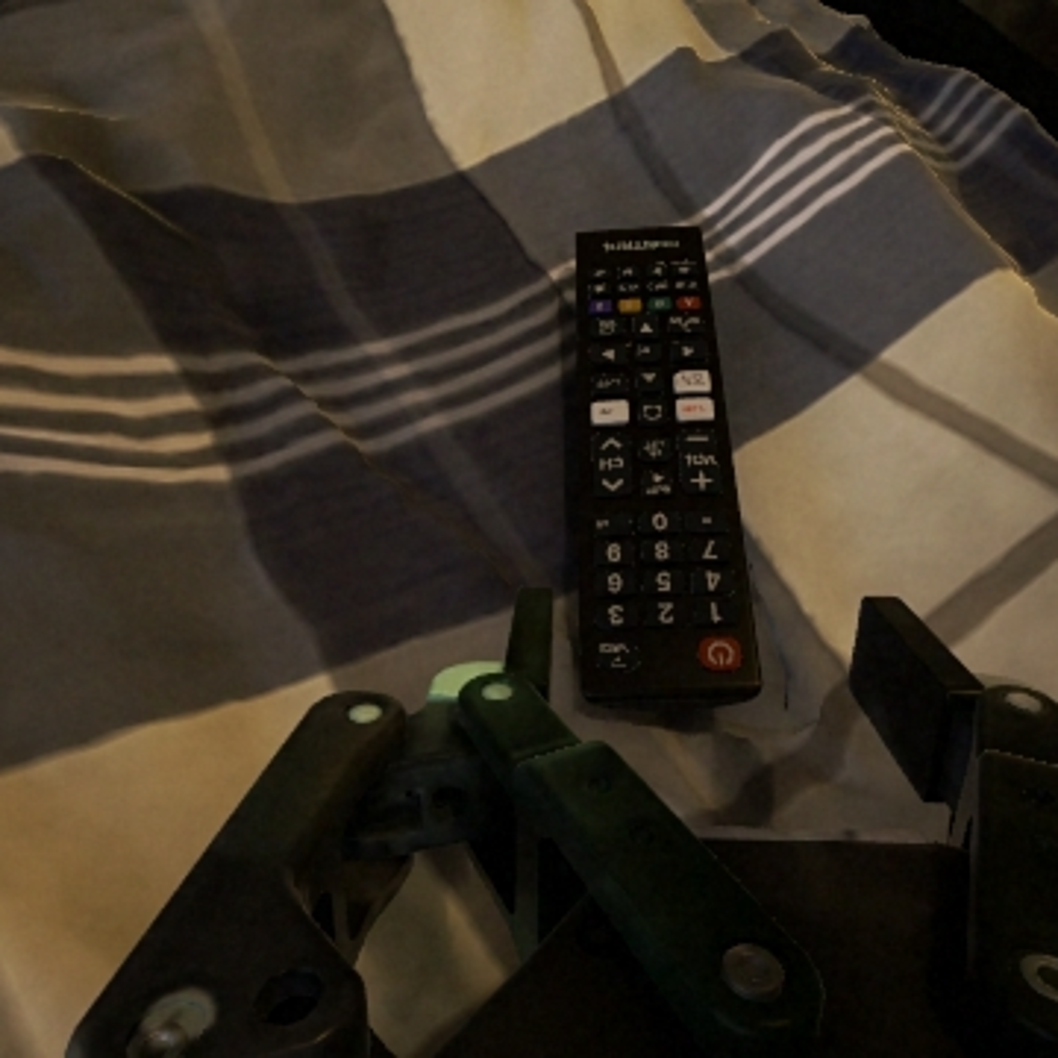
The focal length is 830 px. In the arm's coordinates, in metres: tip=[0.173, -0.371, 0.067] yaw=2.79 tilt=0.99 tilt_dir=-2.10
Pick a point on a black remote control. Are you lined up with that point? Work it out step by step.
Black remote control: pixel (659, 321)
Where the gripper would land if lowered straight down: (655, 673)
Error right in the image ≈ 0.003 m
Error up in the image ≈ 0.112 m
Image right, in the arm's axes = (cos(yaw), sin(yaw)) = (cos(2.79), sin(2.79)) = (-0.939, 0.344)
Image up, in the arm's axes = (-sin(yaw), cos(yaw)) = (-0.344, -0.939)
Move = error right * image right + error up * image up = 0.003 * (-0.939, 0.344) + 0.112 * (-0.344, -0.939) = (-0.041, -0.104) m
Target = tip + move = (0.173, -0.371) + (-0.041, -0.104) = (0.132, -0.475) m
Length of the move = sqrt((-0.041)^2 + (-0.104)^2) = 0.112 m
Lined up (within 0.02 m)? 0.112 >= 0.02, so no
